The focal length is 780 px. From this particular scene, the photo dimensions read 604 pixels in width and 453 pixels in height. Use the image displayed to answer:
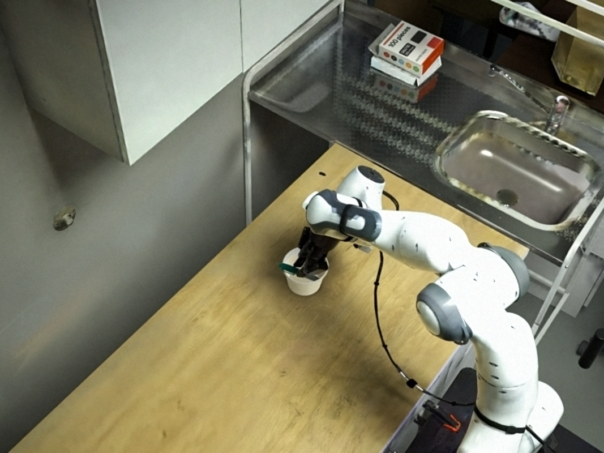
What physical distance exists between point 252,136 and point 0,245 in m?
1.06

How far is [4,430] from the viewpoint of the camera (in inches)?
90.70

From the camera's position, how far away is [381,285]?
2.03 metres

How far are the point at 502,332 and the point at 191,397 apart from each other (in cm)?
79.2

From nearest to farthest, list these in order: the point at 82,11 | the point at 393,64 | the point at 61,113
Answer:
the point at 82,11 < the point at 61,113 < the point at 393,64

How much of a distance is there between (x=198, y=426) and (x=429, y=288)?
2.271 feet

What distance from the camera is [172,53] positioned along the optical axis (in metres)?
1.57

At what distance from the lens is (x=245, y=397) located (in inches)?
71.61

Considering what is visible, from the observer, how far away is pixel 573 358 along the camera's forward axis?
296.1cm

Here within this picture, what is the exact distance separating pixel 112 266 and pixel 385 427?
1.02 metres

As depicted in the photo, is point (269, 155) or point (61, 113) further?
point (269, 155)

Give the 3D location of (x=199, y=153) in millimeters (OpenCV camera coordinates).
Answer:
(-324, -230, 2473)

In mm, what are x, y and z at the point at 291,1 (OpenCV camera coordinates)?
(-26, -536, 1869)

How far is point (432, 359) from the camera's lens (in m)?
1.89

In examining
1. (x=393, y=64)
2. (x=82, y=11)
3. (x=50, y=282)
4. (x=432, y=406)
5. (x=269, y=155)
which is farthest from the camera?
(x=269, y=155)

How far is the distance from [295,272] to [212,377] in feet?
1.08

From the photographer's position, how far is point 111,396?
1.81 m

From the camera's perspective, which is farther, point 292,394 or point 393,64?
point 393,64

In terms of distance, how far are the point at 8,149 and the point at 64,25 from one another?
44.7 centimetres

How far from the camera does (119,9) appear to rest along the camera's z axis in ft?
4.51

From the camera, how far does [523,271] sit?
1399 mm

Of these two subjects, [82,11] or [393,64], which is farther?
[393,64]

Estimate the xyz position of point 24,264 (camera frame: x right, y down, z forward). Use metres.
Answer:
(-0.710, 0.096, 2.007)
